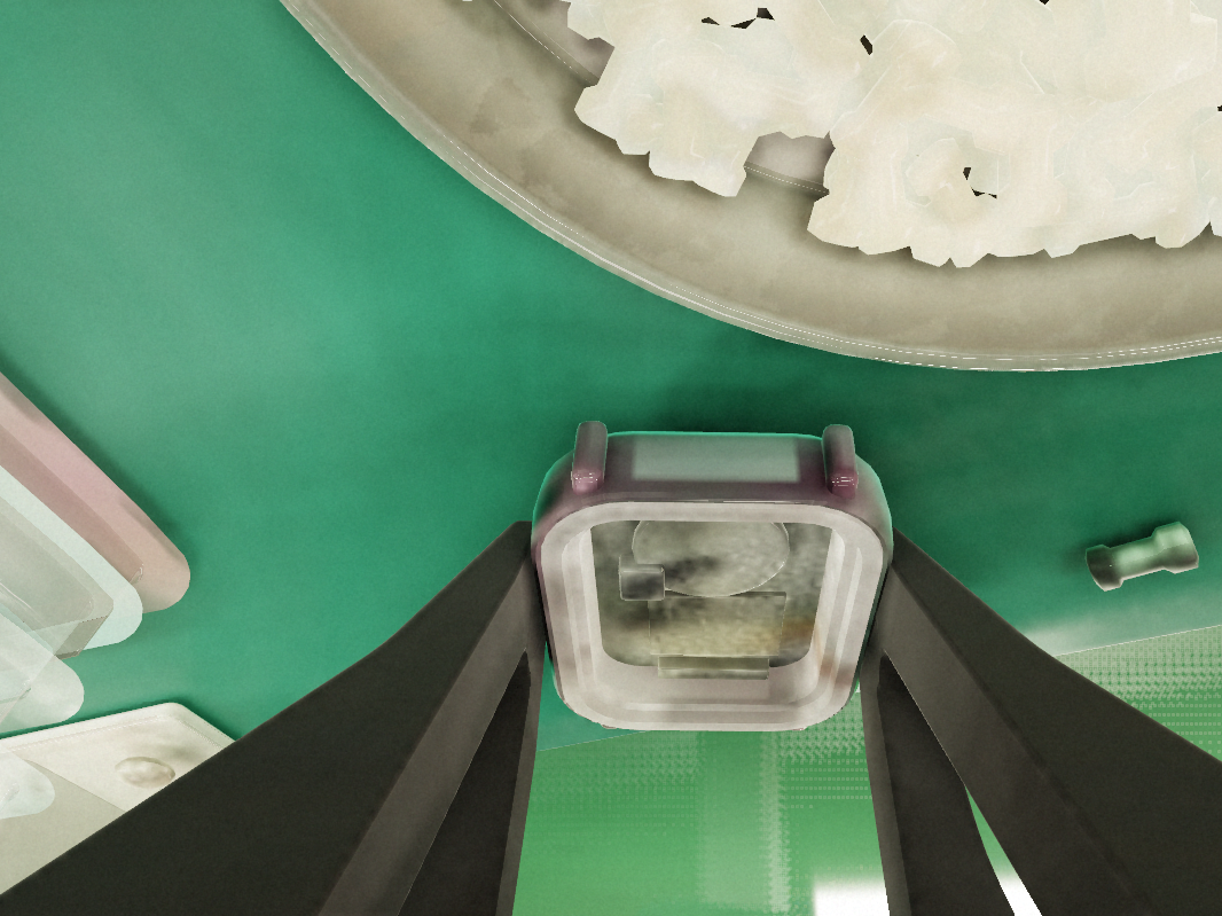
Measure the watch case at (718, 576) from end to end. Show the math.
Physical span ~ 3.5 cm
Edges: (534, 574), (886, 579)
Span in pixels = sqrt((886 - 534)**2 + (579 - 574)**2) = 352 px
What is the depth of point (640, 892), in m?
0.222
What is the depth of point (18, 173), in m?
0.089
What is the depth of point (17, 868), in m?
0.155
